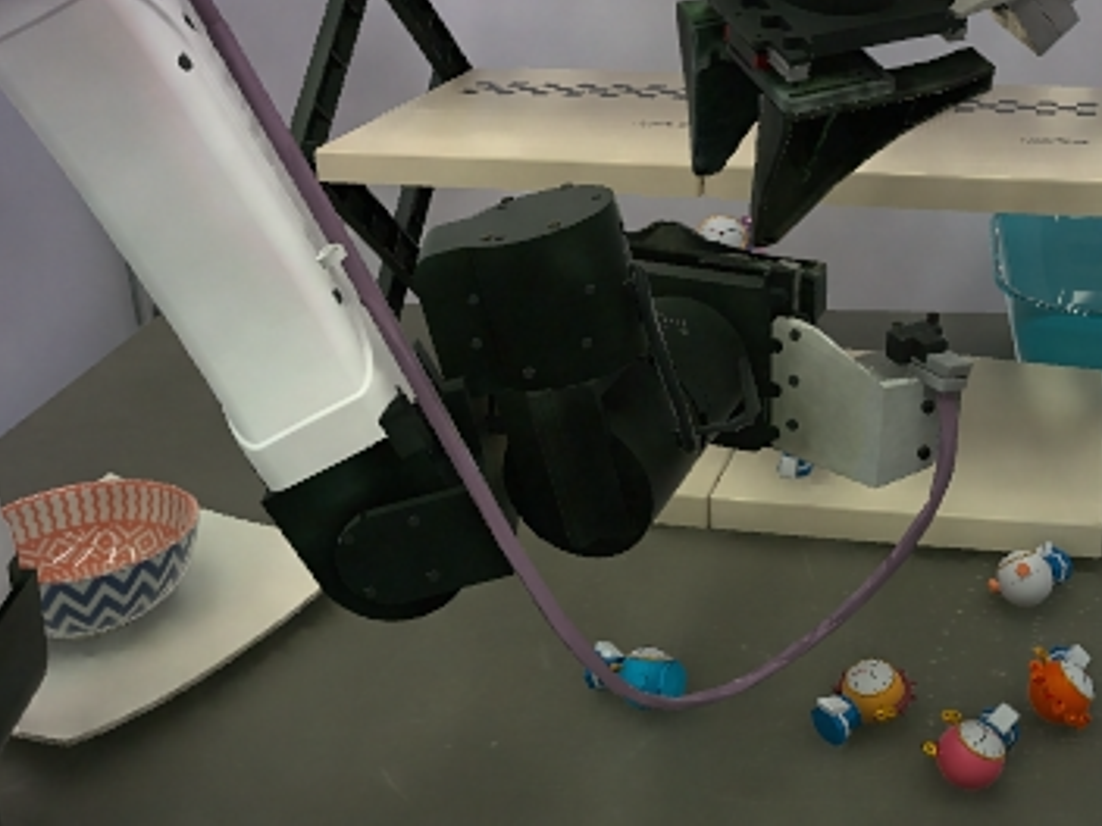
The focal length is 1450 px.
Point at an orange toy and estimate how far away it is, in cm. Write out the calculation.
Location: (1065, 699)
Opposite edges: (1029, 686), (1091, 686)
Span in pixels = 1091 − 1029 = 62 px
True span ≈ 2.9 cm
Distance from the camera = focal length × true span ÷ span in pixels = 1450 × 2.9 ÷ 62 = 67.8 cm
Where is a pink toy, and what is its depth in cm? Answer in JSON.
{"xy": [981, 761], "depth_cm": 63.8}
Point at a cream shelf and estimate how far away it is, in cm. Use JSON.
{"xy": [1031, 430], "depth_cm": 93.3}
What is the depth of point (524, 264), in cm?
46.1
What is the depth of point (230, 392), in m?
0.470
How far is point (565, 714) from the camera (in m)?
0.711
